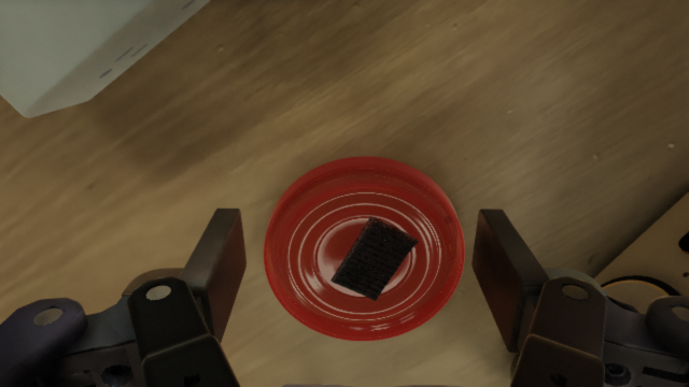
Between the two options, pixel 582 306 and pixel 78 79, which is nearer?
pixel 582 306

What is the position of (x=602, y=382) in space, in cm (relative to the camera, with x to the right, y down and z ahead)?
(3.8, 2.8, 6.4)

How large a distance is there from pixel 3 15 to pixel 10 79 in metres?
0.02

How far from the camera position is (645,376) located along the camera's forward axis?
0.09 m

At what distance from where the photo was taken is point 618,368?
0.09m

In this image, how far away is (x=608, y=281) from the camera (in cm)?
19.0

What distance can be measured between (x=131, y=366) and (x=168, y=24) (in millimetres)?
114

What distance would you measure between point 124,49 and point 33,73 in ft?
0.09

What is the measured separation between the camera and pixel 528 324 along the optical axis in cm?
9.7

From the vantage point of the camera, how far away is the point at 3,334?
0.257 ft

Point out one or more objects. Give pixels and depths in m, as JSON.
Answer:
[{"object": "red round lid", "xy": [347, 273], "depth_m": 0.202}]

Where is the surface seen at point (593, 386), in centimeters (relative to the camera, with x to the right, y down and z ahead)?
(3.6, 2.8, 6.3)

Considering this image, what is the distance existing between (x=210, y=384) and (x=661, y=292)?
0.17 meters

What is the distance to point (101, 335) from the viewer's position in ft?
0.28

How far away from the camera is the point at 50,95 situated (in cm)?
12.8

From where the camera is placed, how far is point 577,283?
0.09 m

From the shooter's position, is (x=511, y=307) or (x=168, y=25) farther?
(x=168, y=25)

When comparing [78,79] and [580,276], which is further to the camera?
[78,79]
